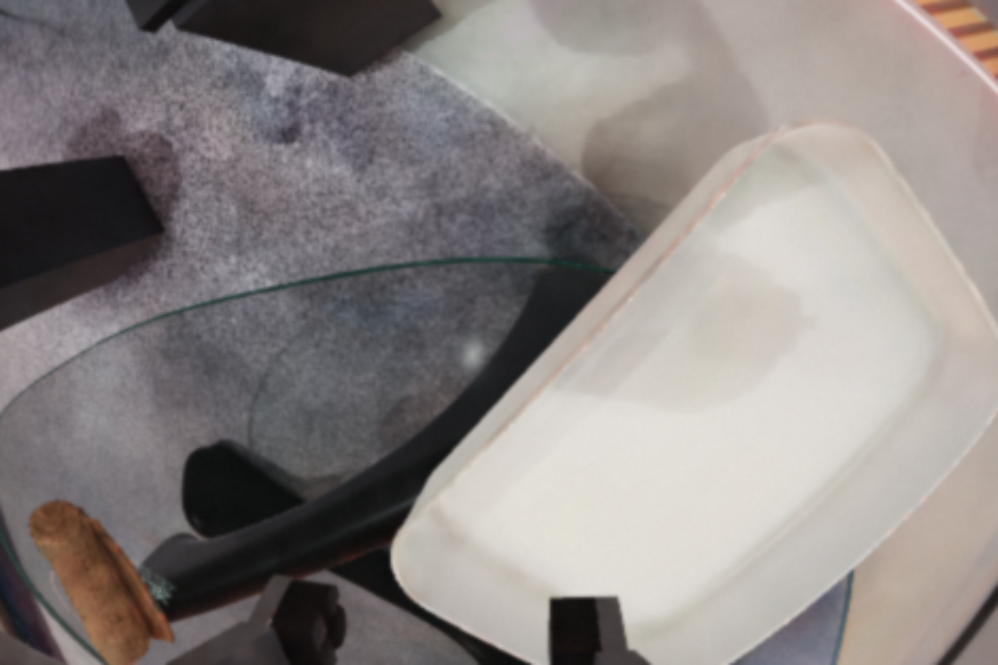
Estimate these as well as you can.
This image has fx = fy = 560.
With 490 mm more along my pointing direction, would I still be short of the white basket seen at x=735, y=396? Answer yes or no.
=> no
How much more must the gripper move forward for its fingers to be level with pixel x=926, y=459?
=> 169 mm
How far left or right should I steer the arm to line up with the white basket?
=> 151 mm right
How far are the pincers' tips from pixel x=778, y=513?
=> 342 mm
Tell me whether pixel x=926, y=459 is left or right of the end effector.
=> right
